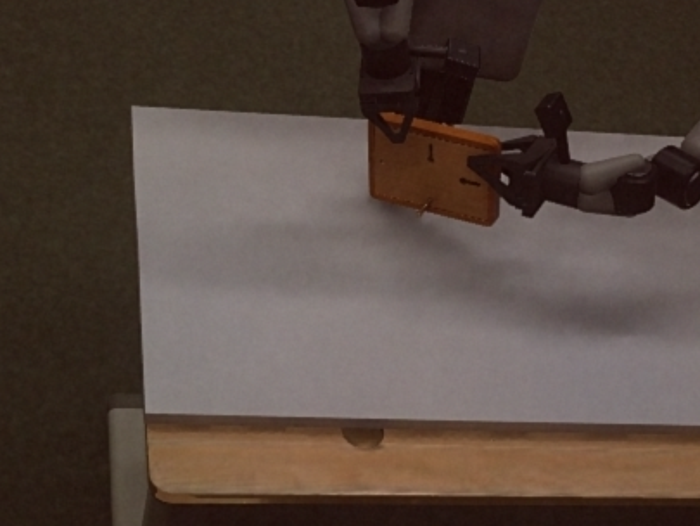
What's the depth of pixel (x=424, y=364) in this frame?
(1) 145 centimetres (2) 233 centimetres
(2) 233 centimetres
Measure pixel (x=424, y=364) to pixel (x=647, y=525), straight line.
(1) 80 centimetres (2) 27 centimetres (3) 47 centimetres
(3) 47 centimetres
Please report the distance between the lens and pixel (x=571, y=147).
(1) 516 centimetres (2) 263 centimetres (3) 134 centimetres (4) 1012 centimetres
(2) 263 centimetres
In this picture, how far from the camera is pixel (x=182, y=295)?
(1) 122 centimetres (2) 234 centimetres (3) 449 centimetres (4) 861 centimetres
(2) 234 centimetres
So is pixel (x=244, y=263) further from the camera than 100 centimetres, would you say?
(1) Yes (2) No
(1) Yes
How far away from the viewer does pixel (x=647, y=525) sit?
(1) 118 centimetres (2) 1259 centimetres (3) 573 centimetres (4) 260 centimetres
(4) 260 centimetres
